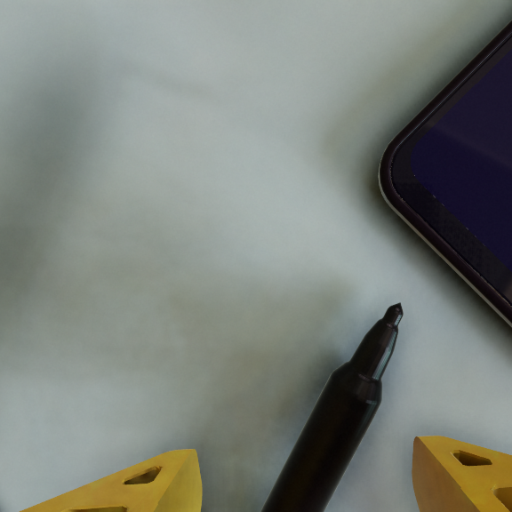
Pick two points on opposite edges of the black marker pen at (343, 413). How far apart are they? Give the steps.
Actual size: about 1.2 cm
Opposite edges: (317, 400), (368, 426)
Size in pixels = sqrt((368 - 317)^2 + (426 - 400)^2) = 57 px
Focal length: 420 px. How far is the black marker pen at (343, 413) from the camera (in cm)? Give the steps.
Distance = focal length * actual size / size in pixels = 420 * 1.2 / 57 = 8.8 cm
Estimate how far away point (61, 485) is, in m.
0.112
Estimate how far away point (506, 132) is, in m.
0.082
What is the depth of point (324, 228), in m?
0.098
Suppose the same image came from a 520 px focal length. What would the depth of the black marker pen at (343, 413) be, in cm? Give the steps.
Distance = focal length * actual size / size in pixels = 520 * 1.2 / 57 = 10.9 cm
